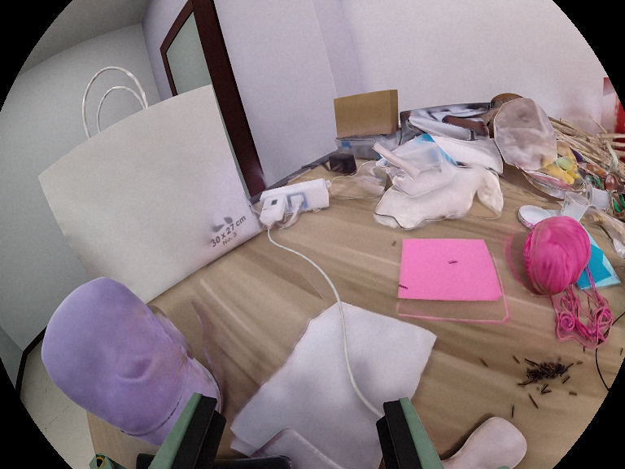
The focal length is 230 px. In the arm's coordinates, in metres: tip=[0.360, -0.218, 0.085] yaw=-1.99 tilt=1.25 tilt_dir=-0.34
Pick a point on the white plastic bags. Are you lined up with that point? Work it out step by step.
White plastic bags: pixel (439, 177)
Going straight down, the gripper lands at: (326, 421)
Gap right in the picture ≈ 0.206 m
Gap up in the picture ≈ 0.280 m
Picture right, in the arm's axes = (cos(yaw), sin(yaw)) = (cos(-1.99), sin(-1.99)) = (-0.407, -0.913)
Picture up, in the arm's axes = (-sin(yaw), cos(yaw)) = (0.913, -0.407)
Move = gap right · picture right + gap up · picture up = 0.206 · (-0.407, -0.913) + 0.280 · (0.913, -0.407) = (0.172, -0.302) m
New position = tip + move = (0.360, -0.218) + (0.172, -0.302) = (0.532, -0.520) m
Length of the move = √(0.172² + (-0.302)²) = 0.348 m
Lined up (within 0.02 m)? 0.348 ≥ 0.02, so no
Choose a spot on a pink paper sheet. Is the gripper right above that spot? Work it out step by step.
Pink paper sheet: pixel (445, 258)
Going straight down, the gripper lands at: (326, 421)
Gap right in the picture ≈ 0.155 m
Gap up in the picture ≈ 0.157 m
Picture right, in the arm's axes = (cos(yaw), sin(yaw)) = (cos(-1.99), sin(-1.99)) = (-0.407, -0.913)
Picture up, in the arm's axes = (-sin(yaw), cos(yaw)) = (0.913, -0.407)
Move = gap right · picture right + gap up · picture up = 0.155 · (-0.407, -0.913) + 0.157 · (0.913, -0.407) = (0.080, -0.205) m
New position = tip + move = (0.360, -0.218) + (0.080, -0.205) = (0.440, -0.423) m
Length of the move = √(0.080² + (-0.205)²) = 0.220 m
Lined up (within 0.02 m)? 0.220 ≥ 0.02, so no
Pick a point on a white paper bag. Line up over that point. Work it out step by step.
White paper bag: pixel (159, 187)
Going straight down, the gripper lands at: (326, 421)
Gap right in the picture ≈ -0.206 m
Gap up in the picture ≈ 0.234 m
Picture right, in the arm's axes = (cos(yaw), sin(yaw)) = (cos(-1.99), sin(-1.99)) = (-0.407, -0.913)
Picture up, in the arm's axes = (-sin(yaw), cos(yaw)) = (0.913, -0.407)
Move = gap right · picture right + gap up · picture up = -0.206 · (-0.407, -0.913) + 0.234 · (0.913, -0.407) = (0.297, 0.093) m
New position = tip + move = (0.360, -0.218) + (0.297, 0.093) = (0.657, -0.125) m
Length of the move = √(0.297² + 0.093²) = 0.311 m
Lined up before moving (within 0.02 m)? 0.311 ≥ 0.02, so no
